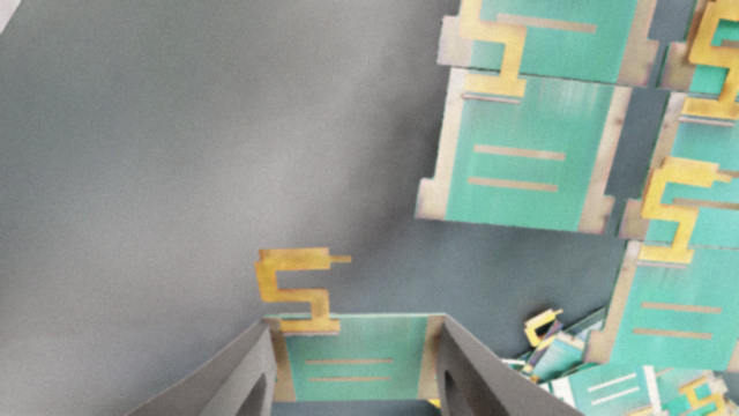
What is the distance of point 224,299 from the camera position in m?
0.190

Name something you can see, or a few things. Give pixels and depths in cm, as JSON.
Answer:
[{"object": "small green board", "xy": [355, 363], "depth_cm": 11.1}]

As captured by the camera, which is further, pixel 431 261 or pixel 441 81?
pixel 431 261

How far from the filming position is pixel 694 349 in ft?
0.388

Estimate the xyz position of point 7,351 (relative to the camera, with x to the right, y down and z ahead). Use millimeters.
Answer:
(-173, 69, 190)

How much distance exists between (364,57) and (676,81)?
0.352 feet

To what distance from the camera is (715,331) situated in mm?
117

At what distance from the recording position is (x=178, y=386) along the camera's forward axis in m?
0.070

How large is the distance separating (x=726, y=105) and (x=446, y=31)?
0.073 metres

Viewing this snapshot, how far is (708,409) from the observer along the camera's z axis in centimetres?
20.7

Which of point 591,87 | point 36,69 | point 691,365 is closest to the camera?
point 591,87

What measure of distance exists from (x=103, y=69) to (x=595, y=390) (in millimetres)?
266

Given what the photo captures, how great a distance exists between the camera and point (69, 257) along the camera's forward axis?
17.9 cm

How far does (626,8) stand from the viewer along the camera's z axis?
0.094 meters

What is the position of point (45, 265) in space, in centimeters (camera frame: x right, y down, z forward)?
(-14.6, 2.6, 18.0)

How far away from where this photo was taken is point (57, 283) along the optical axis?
0.598 feet

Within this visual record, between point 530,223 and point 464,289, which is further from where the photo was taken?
point 464,289

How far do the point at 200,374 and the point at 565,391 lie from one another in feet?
0.613
